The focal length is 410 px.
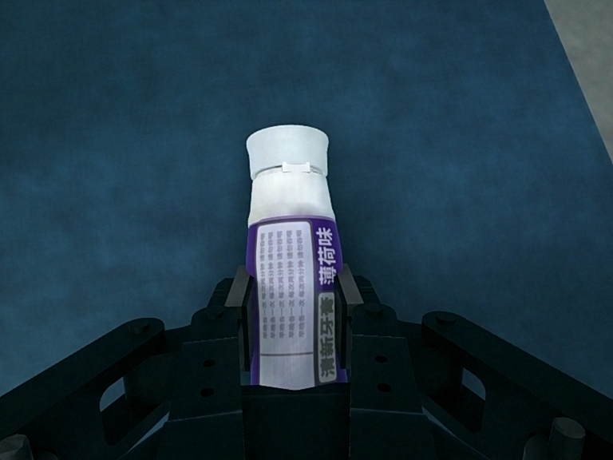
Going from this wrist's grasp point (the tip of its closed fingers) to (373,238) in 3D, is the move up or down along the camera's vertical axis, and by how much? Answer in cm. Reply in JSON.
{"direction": "up", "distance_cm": 2.1}

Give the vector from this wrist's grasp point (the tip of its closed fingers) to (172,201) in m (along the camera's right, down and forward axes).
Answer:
(-0.056, -0.037, 0.031)

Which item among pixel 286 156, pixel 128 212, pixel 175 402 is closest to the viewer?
pixel 175 402

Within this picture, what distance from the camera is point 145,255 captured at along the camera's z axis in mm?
176

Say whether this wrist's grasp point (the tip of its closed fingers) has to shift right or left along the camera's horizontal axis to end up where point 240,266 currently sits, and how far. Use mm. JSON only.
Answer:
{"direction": "left", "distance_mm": 20}

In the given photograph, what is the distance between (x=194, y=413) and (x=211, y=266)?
0.111m

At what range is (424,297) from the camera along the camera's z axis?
176 millimetres

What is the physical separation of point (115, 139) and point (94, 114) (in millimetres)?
17

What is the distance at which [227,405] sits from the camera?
0.229ft

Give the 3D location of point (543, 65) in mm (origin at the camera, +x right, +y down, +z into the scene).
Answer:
(121, -84, 208)

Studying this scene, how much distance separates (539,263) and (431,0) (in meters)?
0.145

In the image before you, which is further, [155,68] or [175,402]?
[155,68]

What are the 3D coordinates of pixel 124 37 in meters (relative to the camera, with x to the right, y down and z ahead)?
(-0.090, -0.096, 0.202)

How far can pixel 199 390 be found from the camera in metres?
0.074

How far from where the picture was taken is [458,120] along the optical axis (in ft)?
0.649

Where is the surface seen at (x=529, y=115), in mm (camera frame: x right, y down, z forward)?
(110, -56, 200)

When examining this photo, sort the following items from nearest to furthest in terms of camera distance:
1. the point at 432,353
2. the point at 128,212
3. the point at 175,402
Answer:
1. the point at 175,402
2. the point at 432,353
3. the point at 128,212

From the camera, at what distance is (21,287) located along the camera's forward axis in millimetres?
170

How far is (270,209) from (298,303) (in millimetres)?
33

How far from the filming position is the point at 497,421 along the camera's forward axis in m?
0.088

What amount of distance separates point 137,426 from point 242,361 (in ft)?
0.103

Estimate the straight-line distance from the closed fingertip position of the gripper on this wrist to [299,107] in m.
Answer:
0.095

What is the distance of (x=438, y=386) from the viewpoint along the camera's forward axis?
10.7 centimetres

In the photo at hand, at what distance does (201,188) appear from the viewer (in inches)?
7.25

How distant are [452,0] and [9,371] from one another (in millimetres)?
270

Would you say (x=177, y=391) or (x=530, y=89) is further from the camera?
(x=530, y=89)
